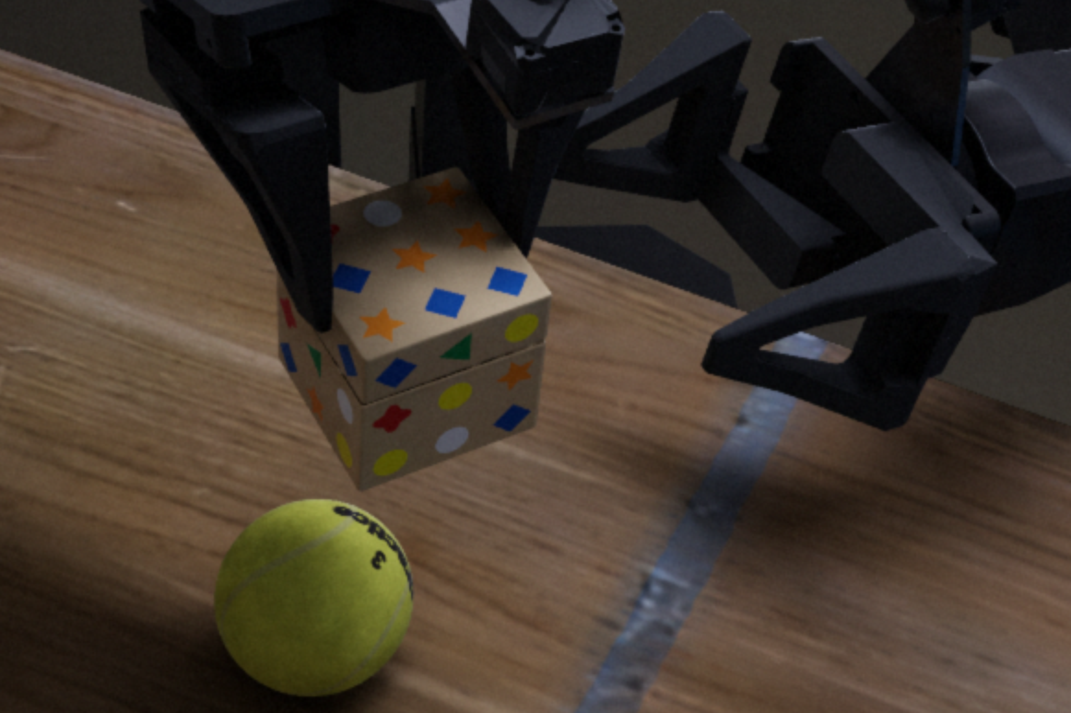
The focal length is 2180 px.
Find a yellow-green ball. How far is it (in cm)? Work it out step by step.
Pixel: (338, 619)
Endpoints: (213, 597), (412, 597)
Span in the image = 412 − 213 = 199 px
Actual span ≈ 6.3 cm
Distance from the camera = focal length × actual span / span in the image = 2180 × 6.3 / 199 = 69.0 cm
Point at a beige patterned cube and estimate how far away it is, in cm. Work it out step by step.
Pixel: (419, 268)
Endpoints: (366, 195), (462, 454)
Span in the image = √((462 − 366)² + (454 − 195)²) = 276 px
Actual span ≈ 7.6 cm
Distance from the camera = focal length × actual span / span in the image = 2180 × 7.6 / 276 = 60.0 cm
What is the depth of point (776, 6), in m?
2.51
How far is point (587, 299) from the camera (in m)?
0.89
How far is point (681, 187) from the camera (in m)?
0.73
